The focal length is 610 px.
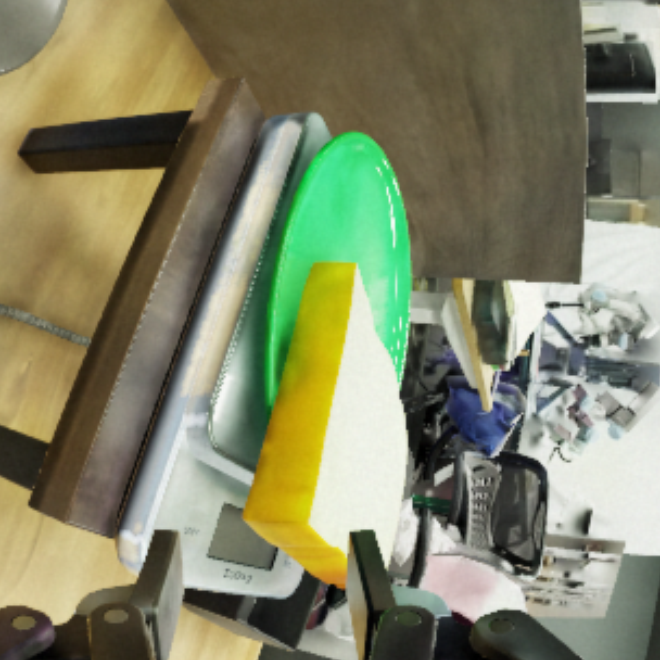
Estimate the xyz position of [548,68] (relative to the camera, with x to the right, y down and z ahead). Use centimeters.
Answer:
(15.5, -17.5, 37.6)

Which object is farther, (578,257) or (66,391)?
(578,257)

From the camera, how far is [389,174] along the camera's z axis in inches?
12.16

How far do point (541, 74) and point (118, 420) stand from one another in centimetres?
35.6

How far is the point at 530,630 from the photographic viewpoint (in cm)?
11.0

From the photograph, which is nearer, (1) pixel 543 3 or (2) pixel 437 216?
(1) pixel 543 3

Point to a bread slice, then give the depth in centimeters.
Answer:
(337, 417), 20.8 centimeters

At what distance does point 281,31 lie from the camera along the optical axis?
1.316 feet

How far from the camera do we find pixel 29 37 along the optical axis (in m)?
0.277

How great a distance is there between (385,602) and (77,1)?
1.189ft

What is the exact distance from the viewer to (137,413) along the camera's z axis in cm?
20.3

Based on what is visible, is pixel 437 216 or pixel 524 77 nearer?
pixel 524 77

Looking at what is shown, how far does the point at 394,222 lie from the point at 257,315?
5.47 inches

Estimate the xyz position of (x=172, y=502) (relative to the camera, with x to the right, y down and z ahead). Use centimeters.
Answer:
(-5.2, 5.9, 19.7)

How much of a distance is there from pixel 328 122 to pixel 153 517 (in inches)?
15.11

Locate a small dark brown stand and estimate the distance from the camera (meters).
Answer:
(144, 311), 0.201 meters

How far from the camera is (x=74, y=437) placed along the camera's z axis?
0.186 metres

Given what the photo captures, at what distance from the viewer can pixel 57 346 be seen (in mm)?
343

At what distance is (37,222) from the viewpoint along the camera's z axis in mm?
317
